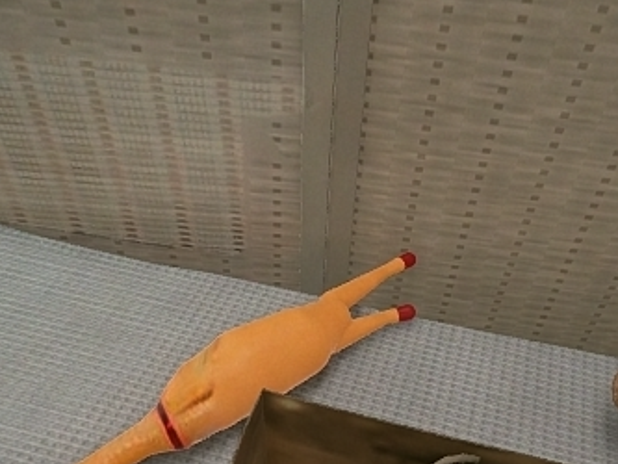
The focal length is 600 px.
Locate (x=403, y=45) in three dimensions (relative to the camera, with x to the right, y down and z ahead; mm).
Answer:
(86, -167, 543)

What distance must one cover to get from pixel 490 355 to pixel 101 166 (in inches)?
18.18

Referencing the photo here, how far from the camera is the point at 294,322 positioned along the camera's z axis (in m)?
0.55

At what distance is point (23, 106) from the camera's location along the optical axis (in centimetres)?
63.4

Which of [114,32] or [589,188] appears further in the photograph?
[589,188]

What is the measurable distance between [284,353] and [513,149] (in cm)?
30.2

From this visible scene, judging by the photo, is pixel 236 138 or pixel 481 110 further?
pixel 236 138

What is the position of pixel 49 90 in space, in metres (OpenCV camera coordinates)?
(-0.250, -0.137, 0.617)

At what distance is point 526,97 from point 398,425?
0.41 m

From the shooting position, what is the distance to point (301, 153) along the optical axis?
0.63 metres

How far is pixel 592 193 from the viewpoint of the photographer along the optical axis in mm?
615

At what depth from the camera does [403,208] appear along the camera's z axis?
2.195 ft

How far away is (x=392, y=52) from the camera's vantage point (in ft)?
1.80

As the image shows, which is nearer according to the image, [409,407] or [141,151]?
[409,407]

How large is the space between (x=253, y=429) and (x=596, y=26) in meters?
0.45

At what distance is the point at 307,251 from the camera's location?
28.69 inches

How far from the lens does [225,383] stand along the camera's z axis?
1.677ft
